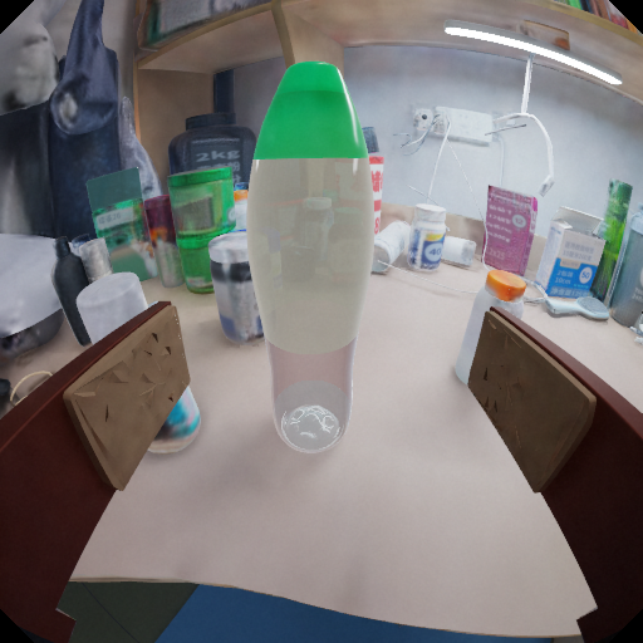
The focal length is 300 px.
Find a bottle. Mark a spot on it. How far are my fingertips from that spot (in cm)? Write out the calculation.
Where the fingertips would meet: pixel (331, 349), depth ≈ 7.1 cm
Bottle: pixel (294, 215), depth ≈ 10.9 cm
Forward = object depth - fingertip depth = 10.9 - 7.1 = 3.8 cm
Right of the fingertips ≈ -1.3 cm
Down from the fingertips ≈ -4.8 cm
Total distance = sqrt(forward^2 + right^2 + down^2) = sqrt(3.8^2 + (-1.3)^2 + (-4.8)^2) = 6.3 cm
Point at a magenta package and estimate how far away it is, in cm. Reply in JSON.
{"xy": [519, 219], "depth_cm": 41.8}
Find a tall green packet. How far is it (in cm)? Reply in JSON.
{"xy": [610, 229], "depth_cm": 33.9}
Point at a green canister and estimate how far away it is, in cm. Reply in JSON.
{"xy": [206, 190], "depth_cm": 32.9}
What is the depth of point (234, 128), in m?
0.481
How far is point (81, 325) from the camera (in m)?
0.279
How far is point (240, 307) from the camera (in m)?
0.281
